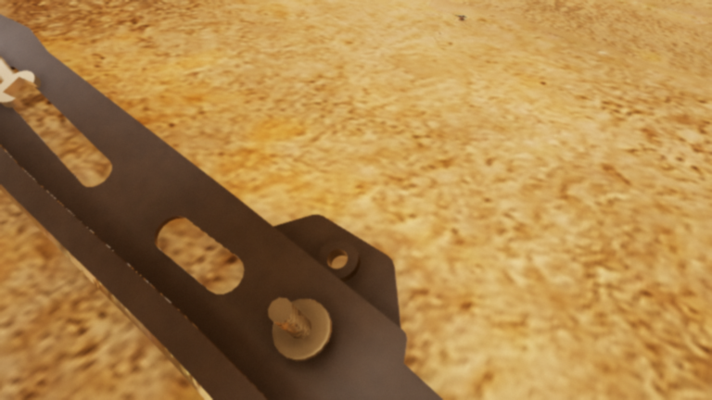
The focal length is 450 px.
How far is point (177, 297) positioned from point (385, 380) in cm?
8.2

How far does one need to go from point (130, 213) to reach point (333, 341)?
0.11 metres

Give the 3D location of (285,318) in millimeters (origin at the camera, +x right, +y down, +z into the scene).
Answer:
(-20, 33, 125)

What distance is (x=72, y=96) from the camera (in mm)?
239

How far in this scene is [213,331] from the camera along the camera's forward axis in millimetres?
156

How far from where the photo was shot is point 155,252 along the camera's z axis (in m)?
0.18

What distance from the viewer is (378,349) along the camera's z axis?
0.467ft

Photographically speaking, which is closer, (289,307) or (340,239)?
(289,307)

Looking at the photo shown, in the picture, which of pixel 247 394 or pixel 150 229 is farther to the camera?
pixel 150 229

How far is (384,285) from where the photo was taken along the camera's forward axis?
0.17 metres

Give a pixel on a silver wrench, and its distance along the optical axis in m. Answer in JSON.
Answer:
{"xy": [12, 78], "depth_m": 0.251}

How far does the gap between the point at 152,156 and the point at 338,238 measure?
9.4 centimetres

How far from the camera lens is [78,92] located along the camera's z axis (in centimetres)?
24.0

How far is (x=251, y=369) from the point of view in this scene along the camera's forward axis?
147 mm

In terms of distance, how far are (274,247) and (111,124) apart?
0.386 ft

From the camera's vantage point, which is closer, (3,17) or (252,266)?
(252,266)

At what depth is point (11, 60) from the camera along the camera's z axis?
0.880 feet

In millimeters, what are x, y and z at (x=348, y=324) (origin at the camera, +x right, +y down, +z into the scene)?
(-3, 41, 148)
